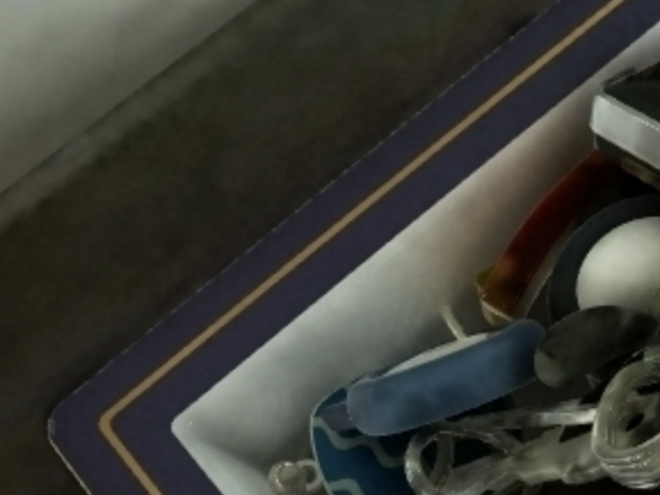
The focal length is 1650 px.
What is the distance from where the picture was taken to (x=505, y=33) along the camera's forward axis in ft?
1.133

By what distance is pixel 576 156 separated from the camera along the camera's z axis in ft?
1.016

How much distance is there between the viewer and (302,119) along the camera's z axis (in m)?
0.348

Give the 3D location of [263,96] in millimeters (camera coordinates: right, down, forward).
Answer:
(-14, -32, 353)

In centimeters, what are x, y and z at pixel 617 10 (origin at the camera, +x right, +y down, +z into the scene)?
(5.4, -4.5, 31.0)

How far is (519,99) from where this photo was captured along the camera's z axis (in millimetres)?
306

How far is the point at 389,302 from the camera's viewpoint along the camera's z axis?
303mm

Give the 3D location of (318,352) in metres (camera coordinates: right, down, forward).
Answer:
(-0.002, 0.019, 0.300)

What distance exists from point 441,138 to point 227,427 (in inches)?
2.62

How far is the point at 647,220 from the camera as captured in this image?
11.32 inches

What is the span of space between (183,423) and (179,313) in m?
0.021

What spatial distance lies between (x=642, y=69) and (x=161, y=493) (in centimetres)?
11.4

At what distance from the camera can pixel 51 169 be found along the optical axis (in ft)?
1.176

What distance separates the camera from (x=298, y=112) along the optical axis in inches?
13.74

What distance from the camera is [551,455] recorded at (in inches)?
10.43

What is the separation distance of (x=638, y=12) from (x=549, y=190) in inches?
1.46
